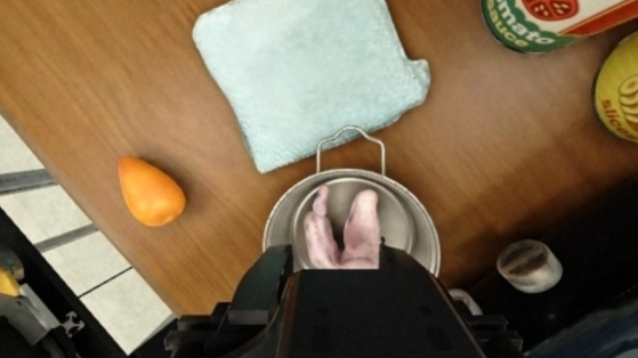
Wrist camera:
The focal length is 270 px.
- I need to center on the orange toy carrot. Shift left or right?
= left
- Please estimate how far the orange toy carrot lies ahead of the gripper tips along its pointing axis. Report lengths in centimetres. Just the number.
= 5.6
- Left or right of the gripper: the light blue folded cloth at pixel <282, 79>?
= left
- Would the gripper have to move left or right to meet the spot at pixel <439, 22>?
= right
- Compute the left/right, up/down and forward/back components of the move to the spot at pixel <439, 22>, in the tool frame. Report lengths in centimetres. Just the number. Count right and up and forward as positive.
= [6.3, 11.8, 6.8]
